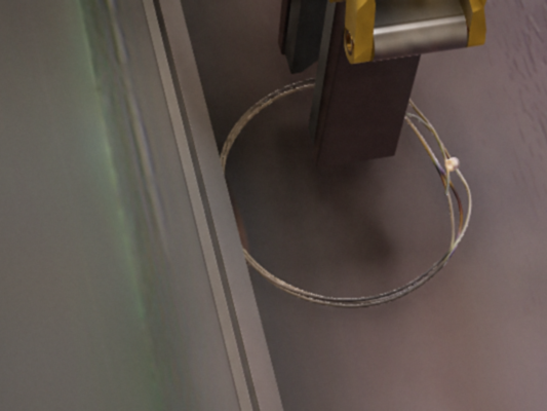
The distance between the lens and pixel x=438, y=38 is 0.506 meters.
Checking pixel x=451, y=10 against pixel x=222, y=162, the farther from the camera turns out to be pixel x=222, y=162.
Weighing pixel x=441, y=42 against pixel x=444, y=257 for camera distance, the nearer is pixel x=441, y=42.
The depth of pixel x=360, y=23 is 0.496 meters.
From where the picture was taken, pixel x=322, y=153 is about 0.576 meters away.
